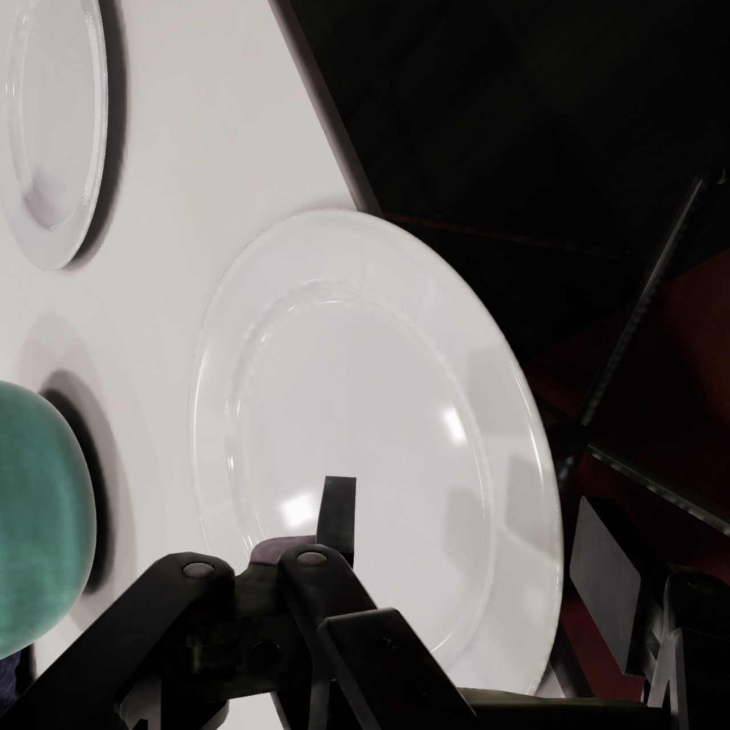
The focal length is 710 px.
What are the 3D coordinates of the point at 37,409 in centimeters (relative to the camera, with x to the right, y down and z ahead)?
(-18.7, 2.6, 40.7)

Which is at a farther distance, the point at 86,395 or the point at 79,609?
the point at 79,609

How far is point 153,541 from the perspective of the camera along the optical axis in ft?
1.235

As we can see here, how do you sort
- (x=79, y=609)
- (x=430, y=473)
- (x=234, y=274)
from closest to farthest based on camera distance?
1. (x=430, y=473)
2. (x=234, y=274)
3. (x=79, y=609)

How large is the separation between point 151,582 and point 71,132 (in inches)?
14.03

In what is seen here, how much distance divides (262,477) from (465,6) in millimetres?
999

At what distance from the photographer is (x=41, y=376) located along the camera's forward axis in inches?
18.91

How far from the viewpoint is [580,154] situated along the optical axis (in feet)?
3.144

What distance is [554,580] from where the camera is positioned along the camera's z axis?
0.178 metres

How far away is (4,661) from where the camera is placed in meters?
0.539

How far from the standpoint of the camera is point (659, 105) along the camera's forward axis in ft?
2.869

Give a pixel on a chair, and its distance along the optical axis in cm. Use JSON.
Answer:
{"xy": [469, 228], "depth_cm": 75.3}

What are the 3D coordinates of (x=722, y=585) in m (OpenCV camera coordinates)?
(0.062, 0.038, 0.124)

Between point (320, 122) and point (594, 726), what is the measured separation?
206mm

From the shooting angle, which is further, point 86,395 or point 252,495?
point 86,395

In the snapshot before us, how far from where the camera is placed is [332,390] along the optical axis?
0.823 ft

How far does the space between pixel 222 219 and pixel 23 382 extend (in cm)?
29.3

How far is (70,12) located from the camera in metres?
0.382
